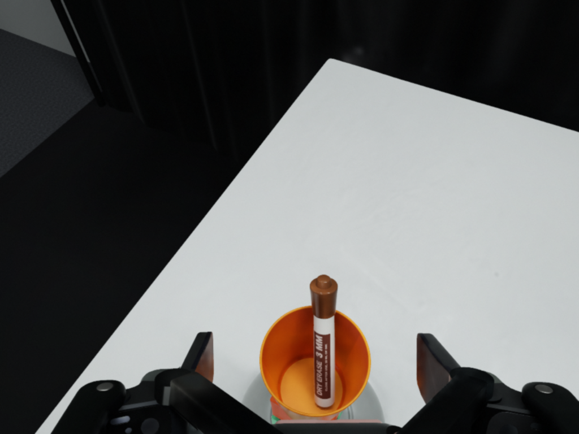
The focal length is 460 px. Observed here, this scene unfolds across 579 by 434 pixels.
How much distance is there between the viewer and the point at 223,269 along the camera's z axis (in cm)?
66.5

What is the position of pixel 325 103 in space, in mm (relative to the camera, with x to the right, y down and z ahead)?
(68, -211, 866)

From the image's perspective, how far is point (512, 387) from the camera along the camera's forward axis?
0.561 meters

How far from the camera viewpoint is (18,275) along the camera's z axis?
4.976 ft

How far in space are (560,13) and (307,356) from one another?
851mm

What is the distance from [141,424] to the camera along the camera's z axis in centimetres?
14.4

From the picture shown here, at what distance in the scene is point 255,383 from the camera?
0.520 metres

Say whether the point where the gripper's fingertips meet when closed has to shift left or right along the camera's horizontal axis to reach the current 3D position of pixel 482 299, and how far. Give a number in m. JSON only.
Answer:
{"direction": "right", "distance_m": 0.251}

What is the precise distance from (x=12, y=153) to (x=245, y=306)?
1.638 m

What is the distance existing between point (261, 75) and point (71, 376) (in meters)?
1.038

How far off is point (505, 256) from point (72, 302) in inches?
50.56

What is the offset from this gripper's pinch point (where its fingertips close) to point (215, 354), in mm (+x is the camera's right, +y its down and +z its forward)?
(-105, 119, 383)

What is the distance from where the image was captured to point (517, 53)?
0.981 metres

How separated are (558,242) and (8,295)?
1527 millimetres

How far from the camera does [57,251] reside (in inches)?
61.74

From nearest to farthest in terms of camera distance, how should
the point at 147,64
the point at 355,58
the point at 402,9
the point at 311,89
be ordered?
1. the point at 311,89
2. the point at 402,9
3. the point at 355,58
4. the point at 147,64

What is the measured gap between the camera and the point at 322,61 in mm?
1265

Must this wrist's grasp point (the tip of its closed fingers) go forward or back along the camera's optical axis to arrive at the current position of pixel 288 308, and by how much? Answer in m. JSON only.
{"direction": "forward", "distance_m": 0.418}

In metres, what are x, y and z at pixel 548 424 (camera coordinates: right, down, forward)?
(0.073, 0.059, 0.132)

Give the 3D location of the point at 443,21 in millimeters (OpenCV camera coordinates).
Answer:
(334, -426, 1011)

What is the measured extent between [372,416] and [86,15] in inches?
64.94

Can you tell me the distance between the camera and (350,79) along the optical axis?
0.904 m

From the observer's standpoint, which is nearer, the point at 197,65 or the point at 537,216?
the point at 537,216

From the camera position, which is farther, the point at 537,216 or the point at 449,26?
the point at 449,26

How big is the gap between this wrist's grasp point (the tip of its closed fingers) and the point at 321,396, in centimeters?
18.1

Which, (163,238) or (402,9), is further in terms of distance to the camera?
(163,238)

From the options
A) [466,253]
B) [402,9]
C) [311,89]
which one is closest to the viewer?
[466,253]
